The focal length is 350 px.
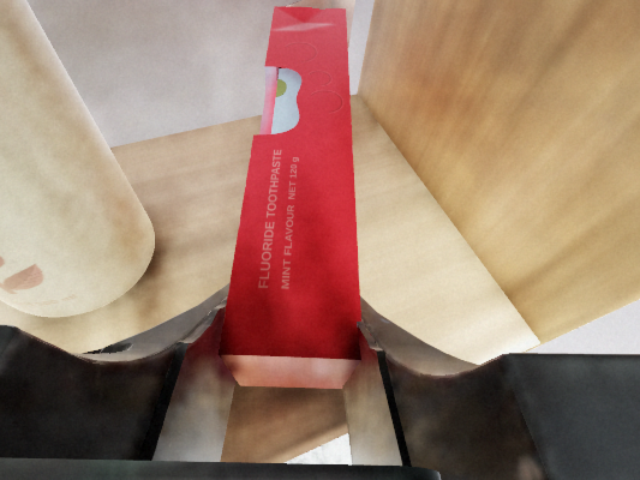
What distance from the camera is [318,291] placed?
0.348 feet

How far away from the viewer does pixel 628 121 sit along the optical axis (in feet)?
0.372

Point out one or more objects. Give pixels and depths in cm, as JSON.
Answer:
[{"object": "red toothpaste box", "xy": [318, 294], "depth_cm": 10.5}]

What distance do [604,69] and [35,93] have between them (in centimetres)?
16.8

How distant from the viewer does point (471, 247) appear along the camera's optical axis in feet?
0.652

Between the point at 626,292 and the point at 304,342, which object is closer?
the point at 304,342

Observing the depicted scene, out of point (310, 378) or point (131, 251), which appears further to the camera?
point (131, 251)

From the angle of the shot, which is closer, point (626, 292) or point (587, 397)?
point (587, 397)

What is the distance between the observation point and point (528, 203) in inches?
6.13

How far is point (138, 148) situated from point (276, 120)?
12.0 centimetres

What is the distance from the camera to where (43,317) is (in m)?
0.159

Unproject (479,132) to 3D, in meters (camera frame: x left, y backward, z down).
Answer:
(-0.074, -0.169, -0.050)

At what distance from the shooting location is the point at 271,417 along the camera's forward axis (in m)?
0.146

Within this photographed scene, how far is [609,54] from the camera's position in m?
0.113

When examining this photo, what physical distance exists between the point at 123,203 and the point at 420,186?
0.163 m

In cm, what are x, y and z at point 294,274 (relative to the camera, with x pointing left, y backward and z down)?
(0.8, -10.8, 1.0)

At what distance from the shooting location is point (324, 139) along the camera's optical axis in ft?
0.459

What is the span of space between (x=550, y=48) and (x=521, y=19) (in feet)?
0.055
